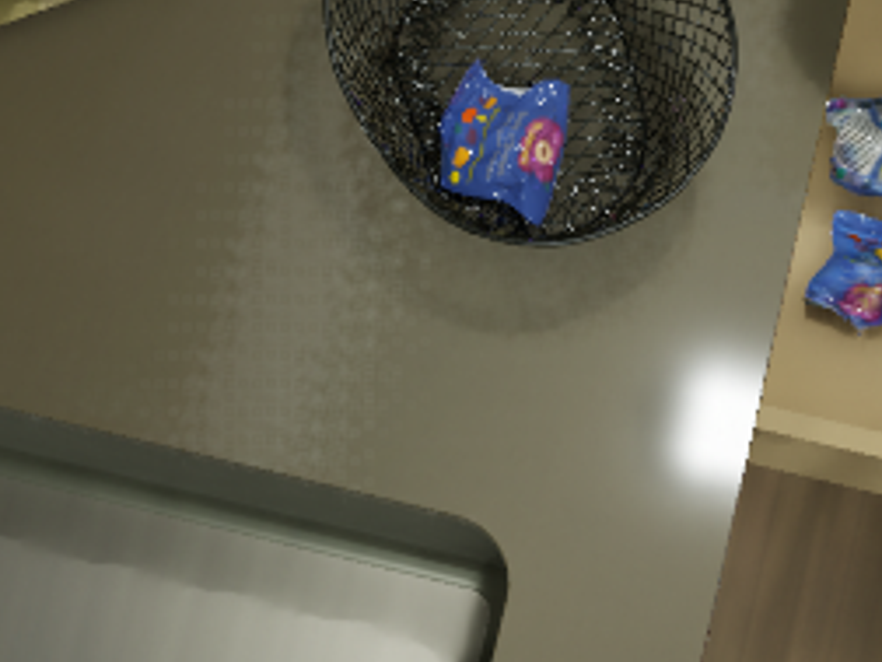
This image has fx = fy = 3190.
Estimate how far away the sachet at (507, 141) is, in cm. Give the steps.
True span ~ 6.0 cm
Opposite edges: (441, 123), (562, 156)
Span in pixels = sqrt((562 - 441)**2 + (156 - 123)**2) = 125 px
Distance from the camera = focal length * true span / span in pixels = 3190 * 6.0 / 125 = 153.1 cm
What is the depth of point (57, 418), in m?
1.50
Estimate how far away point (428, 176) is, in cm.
151.2
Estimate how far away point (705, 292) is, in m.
1.51
